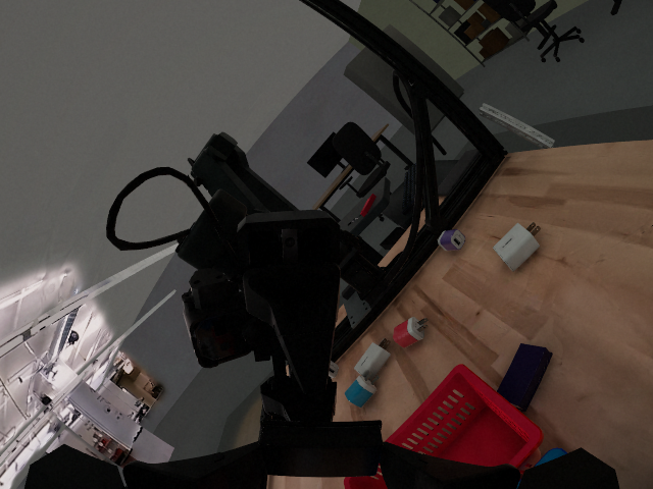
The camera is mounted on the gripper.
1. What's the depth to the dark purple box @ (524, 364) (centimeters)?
It's 21.1 cm away.
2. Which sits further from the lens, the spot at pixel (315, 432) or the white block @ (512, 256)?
Probably the white block @ (512, 256).
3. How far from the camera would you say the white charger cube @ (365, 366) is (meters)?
Its depth is about 0.418 m.
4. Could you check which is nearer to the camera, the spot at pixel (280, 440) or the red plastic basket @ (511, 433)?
The spot at pixel (280, 440) is closest.
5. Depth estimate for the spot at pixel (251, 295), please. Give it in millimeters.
It's roughly 175 mm from the lens.
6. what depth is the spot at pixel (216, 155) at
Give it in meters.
Roughly 0.411 m.
